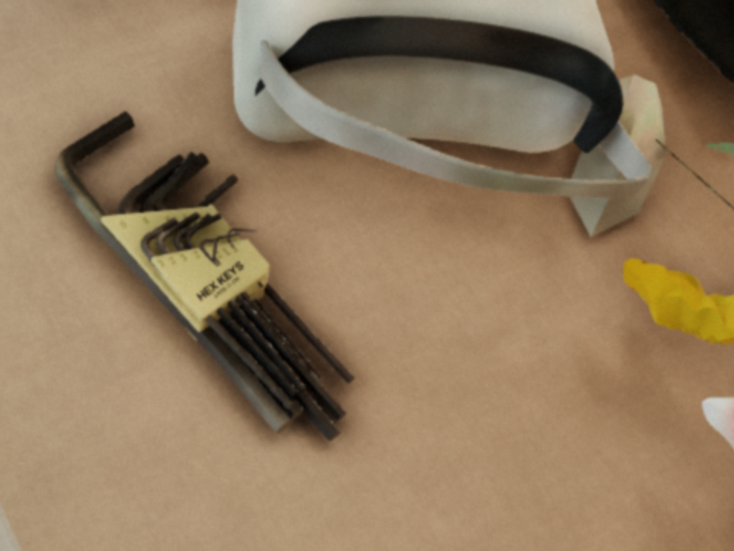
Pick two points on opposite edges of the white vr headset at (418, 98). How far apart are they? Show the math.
Physical size ~ 18.7 cm
Opposite edges: (234, 98), (623, 98)
Apparent size = 623 - 234 = 389 px
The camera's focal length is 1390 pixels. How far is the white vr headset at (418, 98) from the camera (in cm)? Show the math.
Depth = focal length * physical size / apparent size = 1390 * 18.7 / 389 = 66.8 cm
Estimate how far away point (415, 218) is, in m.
0.70
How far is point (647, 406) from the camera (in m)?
0.66
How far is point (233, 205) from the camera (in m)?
0.70
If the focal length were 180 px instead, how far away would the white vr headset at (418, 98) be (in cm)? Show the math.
Depth = focal length * physical size / apparent size = 180 * 18.7 / 389 = 8.7 cm
